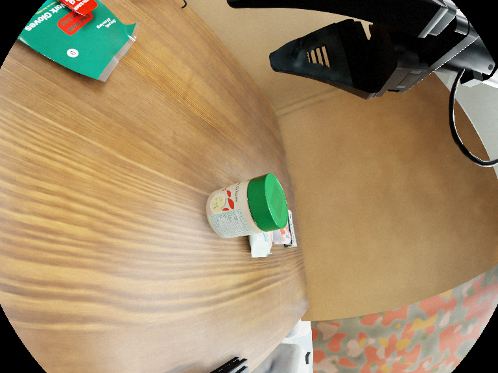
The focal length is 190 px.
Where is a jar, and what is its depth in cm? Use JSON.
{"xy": [231, 208], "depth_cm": 20.8}
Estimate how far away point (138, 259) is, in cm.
13.5
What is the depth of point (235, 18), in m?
0.40
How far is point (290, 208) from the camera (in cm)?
55.3
